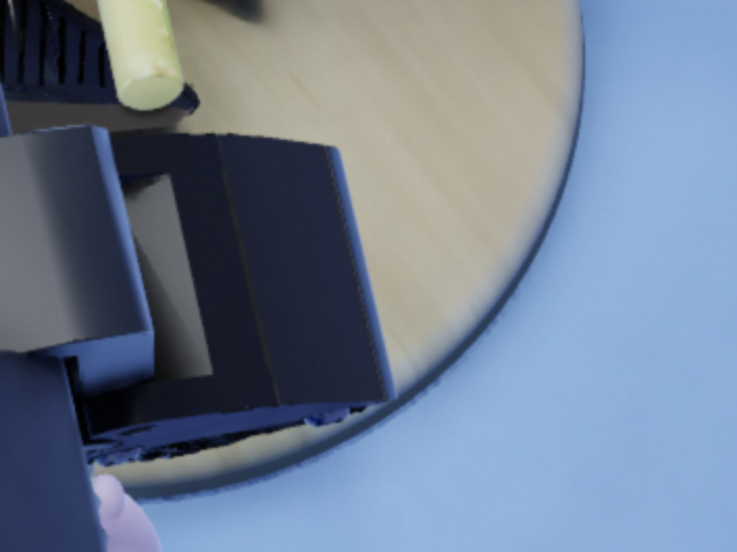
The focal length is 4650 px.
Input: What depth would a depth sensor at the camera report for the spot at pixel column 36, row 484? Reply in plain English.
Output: Looks like 14.5 in.
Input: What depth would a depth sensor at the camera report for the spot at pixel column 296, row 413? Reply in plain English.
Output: Looks like 17.8 in.
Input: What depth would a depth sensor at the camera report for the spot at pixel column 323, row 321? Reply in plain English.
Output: Looks like 17.8 in.
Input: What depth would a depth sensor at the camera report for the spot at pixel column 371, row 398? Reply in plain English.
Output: Looks like 18.1 in.
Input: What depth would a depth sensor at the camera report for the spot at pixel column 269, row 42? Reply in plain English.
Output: Looks like 27.3 in.
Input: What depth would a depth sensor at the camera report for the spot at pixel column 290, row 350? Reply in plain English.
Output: Looks like 17.4 in.
